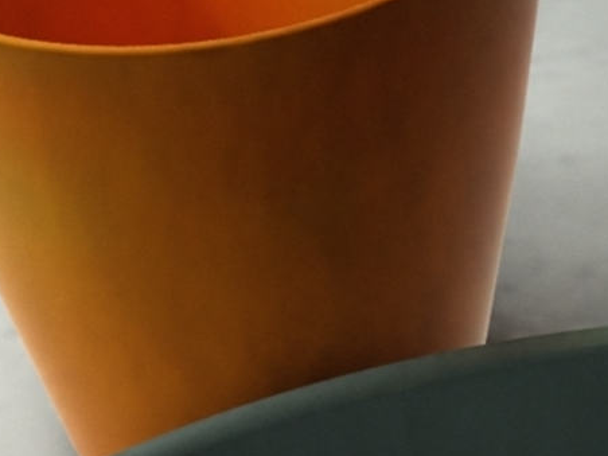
- What depth would a depth sensor at the camera report for the point at 168,42, in metres?
- Around 0.360 meters.
- So how far is the point at 2,340 from the orange cup @ 179,115, in metres?
- Around 0.093 meters.
- What depth does the camera see the orange cup @ 179,115 at, in metres?
- Around 0.284 meters.
- Estimate the depth separation of the point at 2,340 relative to the point at 265,419. In metres, please.
- Around 0.075 meters.
